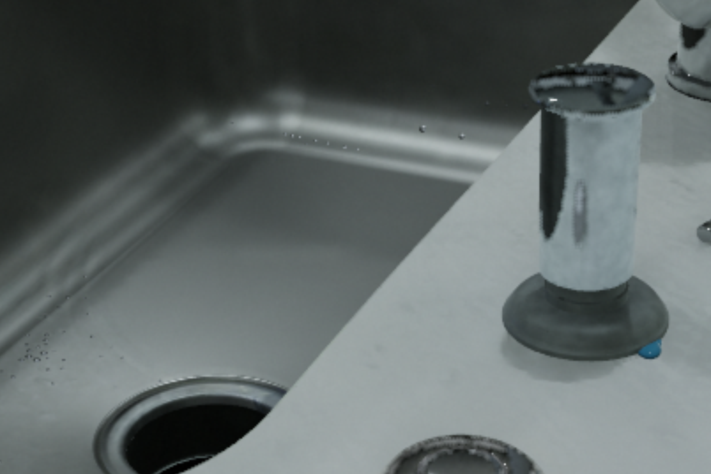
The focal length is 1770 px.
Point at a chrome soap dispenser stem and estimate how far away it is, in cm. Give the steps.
Location: (596, 202)
Opposite edges: (592, 62), (592, 289)
Size in the image = 289 - 62 = 227 px
Actual size: about 6.9 cm
Depth = focal length * actual size / size in the image = 1770 * 6.9 / 227 = 53.8 cm
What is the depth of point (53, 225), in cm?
110.6
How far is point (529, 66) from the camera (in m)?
1.177
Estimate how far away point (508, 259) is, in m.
0.601
